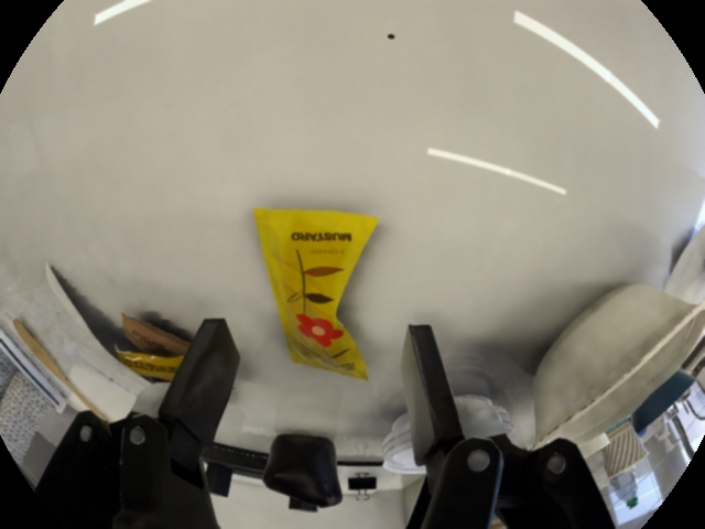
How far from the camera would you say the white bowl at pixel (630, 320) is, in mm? Depth: 74 mm.
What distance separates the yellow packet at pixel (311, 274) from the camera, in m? Maybe 0.09 m.
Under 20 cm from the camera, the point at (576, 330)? Yep.
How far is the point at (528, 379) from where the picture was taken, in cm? Roughly 15 cm from the viewpoint.
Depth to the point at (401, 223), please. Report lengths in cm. The depth is 9 cm.
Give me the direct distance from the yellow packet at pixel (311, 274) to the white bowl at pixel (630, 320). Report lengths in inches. Best guess: 6 in.
